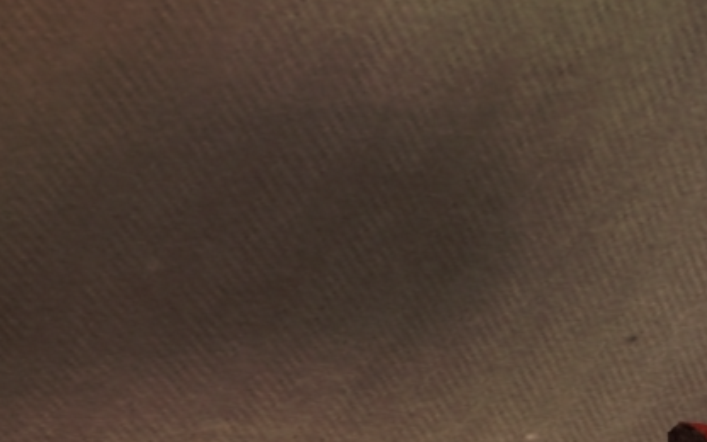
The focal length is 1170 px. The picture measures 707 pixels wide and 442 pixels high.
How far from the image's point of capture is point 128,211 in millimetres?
130

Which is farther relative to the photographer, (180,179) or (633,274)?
(633,274)

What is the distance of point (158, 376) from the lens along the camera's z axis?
14.6cm

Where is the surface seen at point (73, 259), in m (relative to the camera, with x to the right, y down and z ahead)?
(-0.032, 0.004, 0.132)

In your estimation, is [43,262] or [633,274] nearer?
[43,262]

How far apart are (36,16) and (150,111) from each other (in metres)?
0.016

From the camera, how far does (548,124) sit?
5.52 inches

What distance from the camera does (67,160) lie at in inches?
4.89

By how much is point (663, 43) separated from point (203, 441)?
0.248 feet

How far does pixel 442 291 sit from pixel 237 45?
0.151 ft

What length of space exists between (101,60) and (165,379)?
46mm

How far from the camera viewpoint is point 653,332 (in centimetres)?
16.6

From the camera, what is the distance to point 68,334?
138 mm

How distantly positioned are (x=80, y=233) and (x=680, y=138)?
7.3 cm

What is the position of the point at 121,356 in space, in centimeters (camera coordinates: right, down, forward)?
(-2.8, 1.7, 14.2)

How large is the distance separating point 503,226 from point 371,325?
21 millimetres

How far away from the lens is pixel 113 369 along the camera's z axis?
0.143 metres

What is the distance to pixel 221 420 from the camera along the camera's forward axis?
15.3 centimetres

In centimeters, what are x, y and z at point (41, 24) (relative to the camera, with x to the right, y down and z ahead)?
(-3.1, -2.0, 11.5)

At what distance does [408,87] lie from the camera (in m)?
0.132
